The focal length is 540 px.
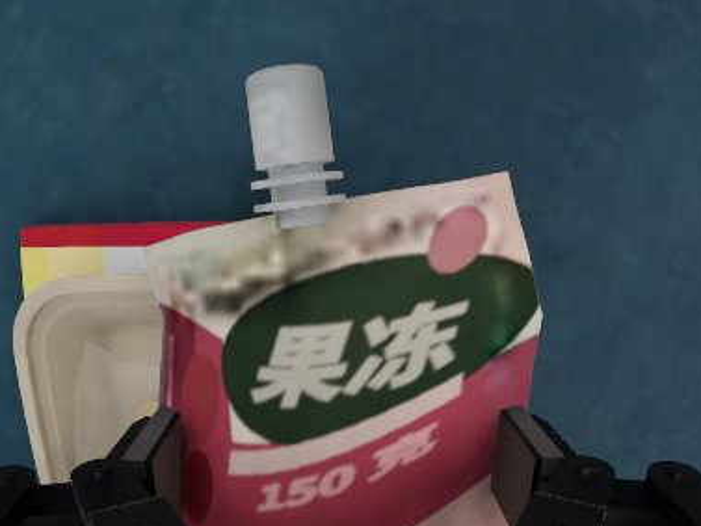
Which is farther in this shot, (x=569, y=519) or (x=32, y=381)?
(x=32, y=381)

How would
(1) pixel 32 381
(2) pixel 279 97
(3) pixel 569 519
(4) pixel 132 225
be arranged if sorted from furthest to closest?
(4) pixel 132 225 > (1) pixel 32 381 > (2) pixel 279 97 > (3) pixel 569 519

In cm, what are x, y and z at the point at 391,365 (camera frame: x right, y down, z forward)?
(0.9, 2.1, 11.2)

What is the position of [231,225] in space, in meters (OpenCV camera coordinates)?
(-0.027, -0.009, 0.120)

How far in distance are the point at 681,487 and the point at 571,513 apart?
31mm

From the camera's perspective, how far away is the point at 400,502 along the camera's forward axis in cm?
11.0

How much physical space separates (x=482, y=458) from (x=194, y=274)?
3.21 inches

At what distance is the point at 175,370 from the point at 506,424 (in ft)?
0.259

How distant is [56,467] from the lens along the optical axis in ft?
0.627

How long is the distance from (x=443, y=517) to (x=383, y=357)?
44 mm

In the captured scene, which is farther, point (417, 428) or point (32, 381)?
point (32, 381)

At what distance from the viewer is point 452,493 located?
0.119 metres

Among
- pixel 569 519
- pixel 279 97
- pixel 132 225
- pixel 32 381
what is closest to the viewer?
pixel 569 519

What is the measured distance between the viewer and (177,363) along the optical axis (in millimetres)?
122

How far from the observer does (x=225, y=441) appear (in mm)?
108

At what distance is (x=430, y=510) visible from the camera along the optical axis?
0.379ft

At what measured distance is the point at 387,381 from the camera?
11.2 cm

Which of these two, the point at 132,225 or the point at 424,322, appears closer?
the point at 424,322

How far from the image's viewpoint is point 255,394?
0.357 feet

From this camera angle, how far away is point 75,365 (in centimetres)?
20.0

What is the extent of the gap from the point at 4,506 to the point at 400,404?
0.081m

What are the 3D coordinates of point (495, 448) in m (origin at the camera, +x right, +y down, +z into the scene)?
(0.036, 0.045, 0.125)

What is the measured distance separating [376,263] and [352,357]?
0.021 meters
